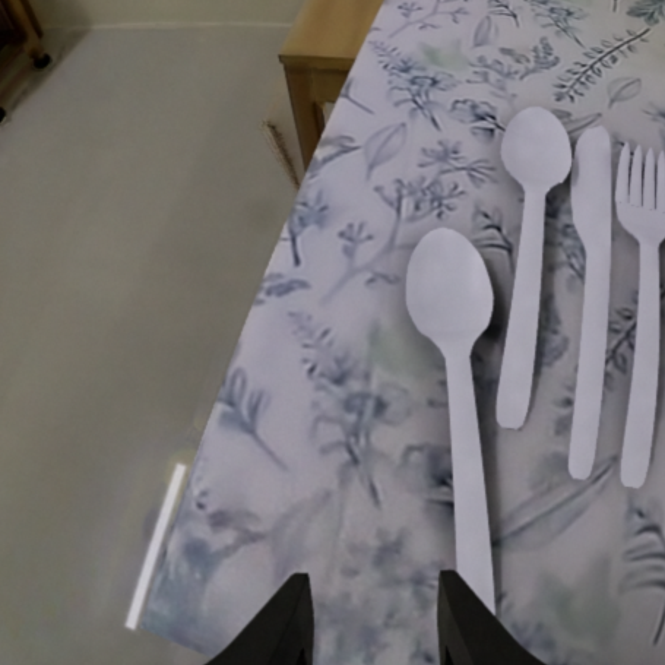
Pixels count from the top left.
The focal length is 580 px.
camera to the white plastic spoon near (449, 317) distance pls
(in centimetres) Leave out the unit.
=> 21
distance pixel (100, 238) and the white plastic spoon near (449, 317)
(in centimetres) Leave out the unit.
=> 118
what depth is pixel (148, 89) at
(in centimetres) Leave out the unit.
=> 145
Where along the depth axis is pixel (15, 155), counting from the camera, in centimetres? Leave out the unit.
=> 141
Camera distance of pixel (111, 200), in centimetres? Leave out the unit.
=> 128
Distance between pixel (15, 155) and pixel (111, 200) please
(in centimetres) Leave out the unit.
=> 43
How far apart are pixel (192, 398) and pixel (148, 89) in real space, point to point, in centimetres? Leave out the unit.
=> 92
